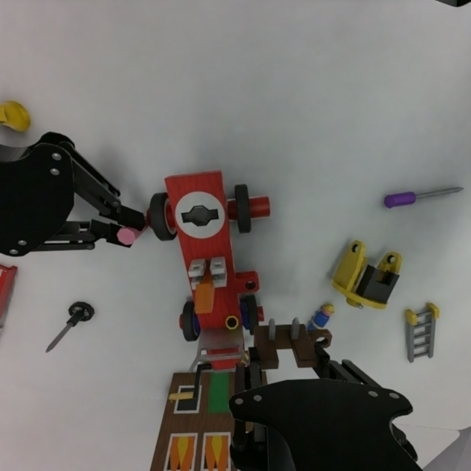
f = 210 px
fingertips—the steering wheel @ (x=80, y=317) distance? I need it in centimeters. 26.1
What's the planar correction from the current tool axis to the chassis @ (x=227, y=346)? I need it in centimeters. left by 4.9 and down by 1.2
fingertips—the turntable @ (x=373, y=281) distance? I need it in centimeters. 12.2
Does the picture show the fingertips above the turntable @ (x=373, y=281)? no
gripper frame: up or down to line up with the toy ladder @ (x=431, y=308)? up
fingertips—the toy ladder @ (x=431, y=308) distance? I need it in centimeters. 25.4
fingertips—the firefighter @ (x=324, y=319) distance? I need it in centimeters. 13.5
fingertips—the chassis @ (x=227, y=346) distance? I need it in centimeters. 7.2
